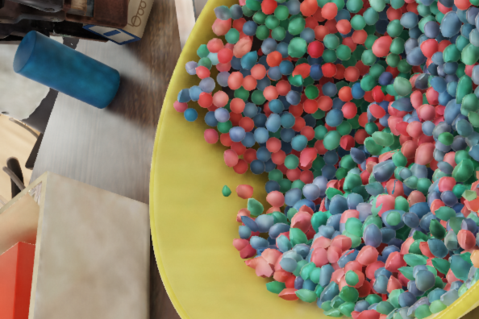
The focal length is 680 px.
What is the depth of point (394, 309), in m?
0.210
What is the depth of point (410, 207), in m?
0.239
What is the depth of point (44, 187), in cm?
33.3
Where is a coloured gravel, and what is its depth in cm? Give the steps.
Position in the image: (326, 273)
Endpoints: (296, 300), (334, 230)
Size in the image = sqrt((334 - 296)**2 + (300 - 230)**2) = 80 px
Physical size ~ 2.8 cm
Distance from the camera = focal length * physical size / size in the image = 680 * 2.8 / 80 = 23.8 cm
